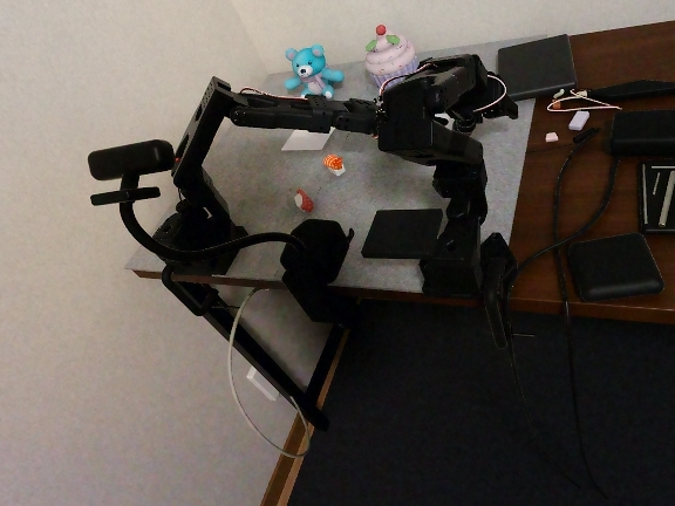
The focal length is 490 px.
quick check: the flat drive at column 543, row 59 or the black rounded square case at column 618, row 257 closer to cam?
The black rounded square case

quick check: the blue toy bear at column 325, row 77 or the power supply at column 639, row 134 closer to cam?
The power supply

quick check: pixel column 213, row 267 or pixel column 320, row 2 closer to cam?
Pixel column 213, row 267

quick check: pixel column 81, row 255 or pixel column 409, row 410 closer to cam?
Pixel column 81, row 255

quick check: pixel column 133, row 219 or pixel column 96, row 139 closer to cam?
Pixel column 133, row 219

